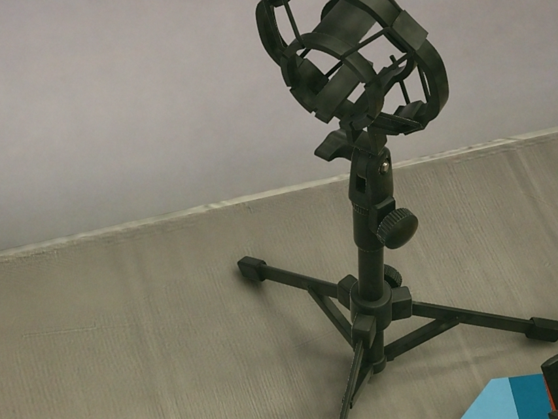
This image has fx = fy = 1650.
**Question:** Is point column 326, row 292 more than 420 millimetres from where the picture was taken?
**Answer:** yes

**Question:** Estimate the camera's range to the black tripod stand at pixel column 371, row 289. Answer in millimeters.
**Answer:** 894 millimetres

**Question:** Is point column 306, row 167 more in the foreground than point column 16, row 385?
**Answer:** no

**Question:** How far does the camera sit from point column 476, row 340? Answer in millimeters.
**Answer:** 976 millimetres

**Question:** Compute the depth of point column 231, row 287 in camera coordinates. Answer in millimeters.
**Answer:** 1011 millimetres

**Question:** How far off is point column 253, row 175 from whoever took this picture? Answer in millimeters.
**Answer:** 1119 millimetres

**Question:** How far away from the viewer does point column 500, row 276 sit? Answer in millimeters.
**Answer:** 1007 millimetres

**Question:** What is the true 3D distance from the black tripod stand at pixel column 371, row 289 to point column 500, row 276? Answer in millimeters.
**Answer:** 142 millimetres

